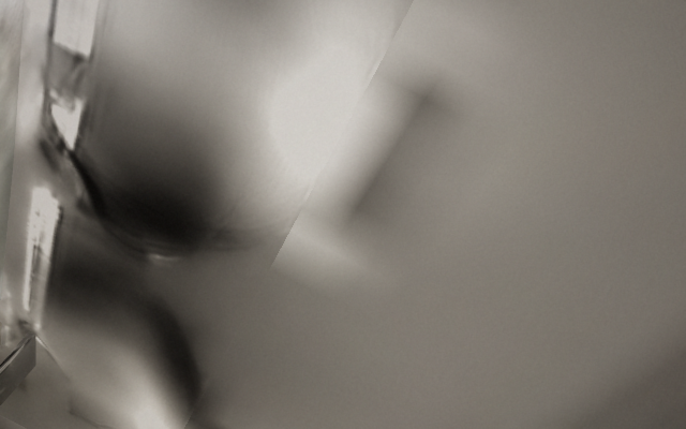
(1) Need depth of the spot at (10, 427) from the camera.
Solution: About 1.128 m from the camera.
